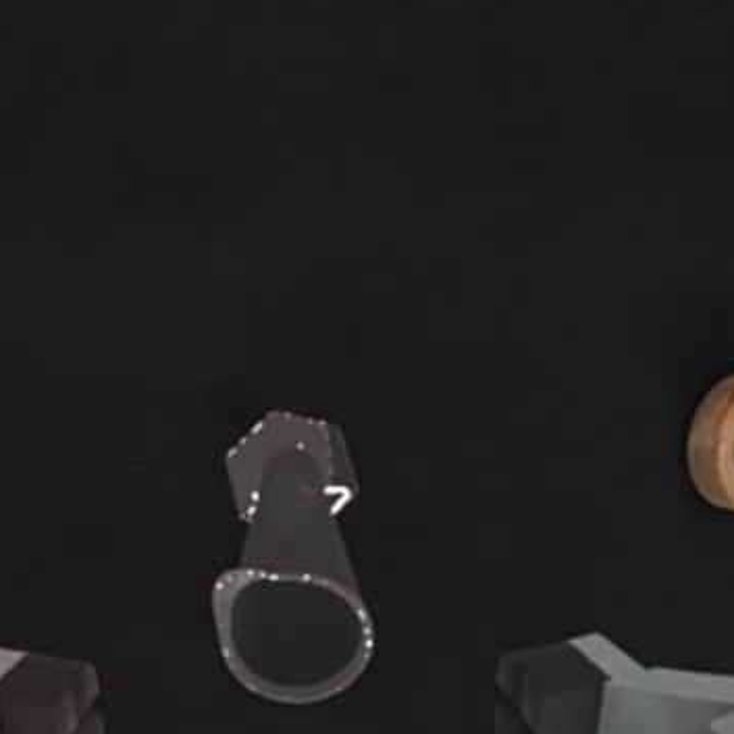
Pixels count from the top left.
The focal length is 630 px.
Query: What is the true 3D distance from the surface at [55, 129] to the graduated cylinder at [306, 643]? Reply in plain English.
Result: It comes to 11.3 inches.
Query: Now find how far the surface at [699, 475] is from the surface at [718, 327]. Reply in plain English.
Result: That's roughly 3.4 inches.
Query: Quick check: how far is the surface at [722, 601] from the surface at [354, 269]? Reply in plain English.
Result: Around 11.9 inches.
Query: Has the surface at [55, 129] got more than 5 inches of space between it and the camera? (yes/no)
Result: yes
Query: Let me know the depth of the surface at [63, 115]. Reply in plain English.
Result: Close to 11.4 inches.
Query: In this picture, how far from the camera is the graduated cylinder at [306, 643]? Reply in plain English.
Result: I'd estimate 5.2 inches.
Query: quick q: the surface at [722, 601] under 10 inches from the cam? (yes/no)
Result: no
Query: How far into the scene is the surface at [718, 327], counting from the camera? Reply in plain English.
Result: Estimated at 13.1 inches.
